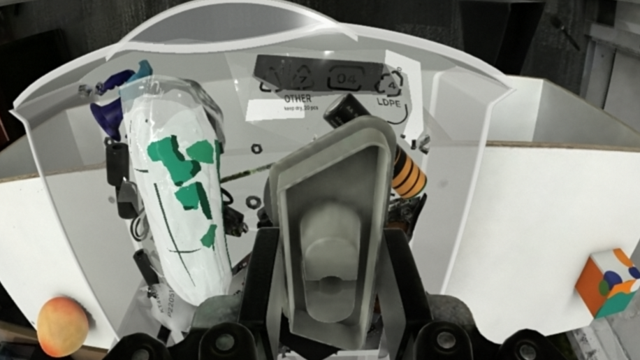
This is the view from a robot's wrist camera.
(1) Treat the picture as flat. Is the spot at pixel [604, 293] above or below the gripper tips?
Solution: below
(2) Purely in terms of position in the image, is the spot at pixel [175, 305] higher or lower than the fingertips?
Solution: lower
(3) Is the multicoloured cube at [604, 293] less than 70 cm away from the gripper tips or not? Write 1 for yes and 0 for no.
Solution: 1
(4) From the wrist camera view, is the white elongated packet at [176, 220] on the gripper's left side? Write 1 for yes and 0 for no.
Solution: 1
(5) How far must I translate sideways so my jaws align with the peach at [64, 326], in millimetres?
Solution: left 322
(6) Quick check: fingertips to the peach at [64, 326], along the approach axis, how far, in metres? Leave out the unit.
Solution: 0.111
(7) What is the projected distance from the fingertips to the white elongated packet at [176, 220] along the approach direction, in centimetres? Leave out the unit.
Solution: 0.8
